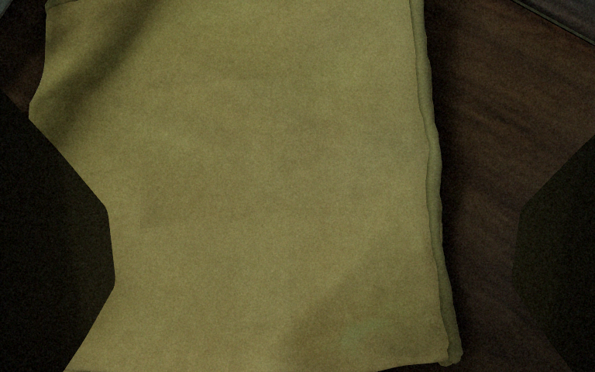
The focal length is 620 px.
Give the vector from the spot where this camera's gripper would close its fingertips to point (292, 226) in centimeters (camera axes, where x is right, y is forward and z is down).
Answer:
(-0.3, 4.8, 0.1)

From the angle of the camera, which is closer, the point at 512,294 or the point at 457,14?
the point at 512,294

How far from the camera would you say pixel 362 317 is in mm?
125

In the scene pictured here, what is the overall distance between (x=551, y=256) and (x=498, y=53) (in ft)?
0.299

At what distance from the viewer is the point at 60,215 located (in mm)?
67

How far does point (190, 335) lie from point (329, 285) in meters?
0.030

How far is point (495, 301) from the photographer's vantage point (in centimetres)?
13.1

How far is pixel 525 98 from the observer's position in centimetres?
14.7

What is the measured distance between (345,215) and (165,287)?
0.041 meters

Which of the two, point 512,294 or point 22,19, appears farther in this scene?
point 22,19

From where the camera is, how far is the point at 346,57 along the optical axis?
0.470 feet

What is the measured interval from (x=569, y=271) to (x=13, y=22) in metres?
0.159

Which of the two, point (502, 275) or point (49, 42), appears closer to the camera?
point (502, 275)

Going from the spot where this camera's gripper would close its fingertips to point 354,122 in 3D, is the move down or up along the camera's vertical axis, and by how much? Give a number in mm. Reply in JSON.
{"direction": "up", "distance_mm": 22}

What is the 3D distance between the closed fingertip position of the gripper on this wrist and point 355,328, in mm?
45

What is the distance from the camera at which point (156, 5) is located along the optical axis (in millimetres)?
158

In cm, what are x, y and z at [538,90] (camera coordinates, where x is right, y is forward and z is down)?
(5.7, 14.7, -2.3)

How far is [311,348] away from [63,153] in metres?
0.072

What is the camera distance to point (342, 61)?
14.3 centimetres

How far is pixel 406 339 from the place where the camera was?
4.69 inches

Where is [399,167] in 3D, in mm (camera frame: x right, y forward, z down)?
(22, 132, -4)

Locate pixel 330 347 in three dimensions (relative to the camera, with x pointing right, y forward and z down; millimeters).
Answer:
(7, 122, 32)

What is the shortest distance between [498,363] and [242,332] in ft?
0.173

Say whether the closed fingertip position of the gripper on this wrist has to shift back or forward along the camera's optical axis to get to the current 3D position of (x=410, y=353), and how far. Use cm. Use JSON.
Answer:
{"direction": "forward", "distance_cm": 3.2}

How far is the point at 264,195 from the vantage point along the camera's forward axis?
0.138 m
